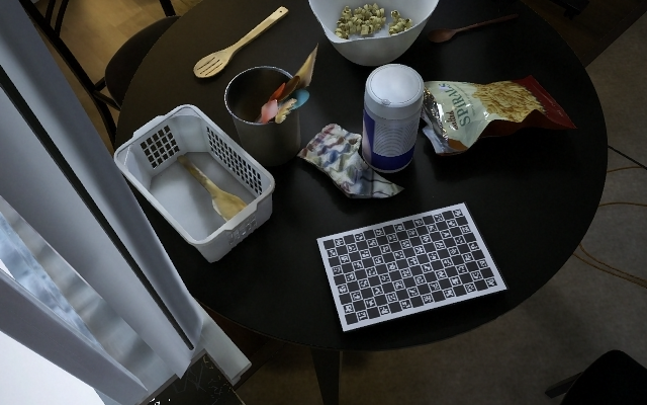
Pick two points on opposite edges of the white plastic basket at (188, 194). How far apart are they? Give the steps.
Real span ≈ 29.5 cm
Opposite edges: (145, 124), (252, 231)
Span in the image = sqrt((252 - 145)^2 + (231 - 124)^2) = 151 px
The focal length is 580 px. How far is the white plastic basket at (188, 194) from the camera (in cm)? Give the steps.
Distance = focal length * real span / span in the image = 580 * 29.5 / 151 = 113.3 cm
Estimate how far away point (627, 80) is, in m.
2.280
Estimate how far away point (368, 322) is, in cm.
100.4
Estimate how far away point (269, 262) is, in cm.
109.9
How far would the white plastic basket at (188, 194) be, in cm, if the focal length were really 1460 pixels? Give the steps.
Distance = focal length * real span / span in the image = 1460 * 29.5 / 151 = 285.2 cm
